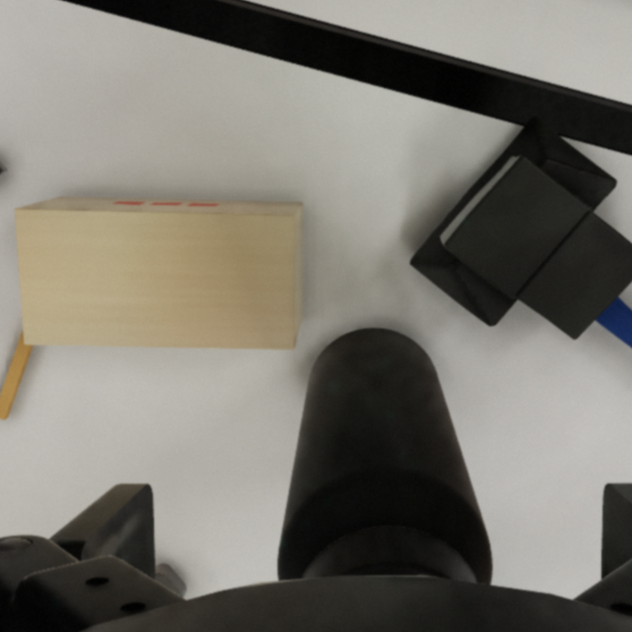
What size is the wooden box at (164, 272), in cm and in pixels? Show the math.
True size ~ 13.5 cm
Edges: (18, 270), (302, 275)
Size in pixels = sqrt((302 - 18)**2 + (275 - 270)**2) = 284 px
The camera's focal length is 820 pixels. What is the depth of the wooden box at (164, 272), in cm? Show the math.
Distance from the camera = focal length * true size / size in pixels = 820 * 13.5 / 284 = 39.0 cm
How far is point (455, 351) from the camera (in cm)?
46.9
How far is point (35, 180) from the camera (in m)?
0.444
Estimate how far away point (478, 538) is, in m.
0.274
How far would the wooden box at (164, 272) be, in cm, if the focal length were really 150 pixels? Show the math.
Distance from the camera = focal length * true size / size in pixels = 150 * 13.5 / 284 = 7.1 cm
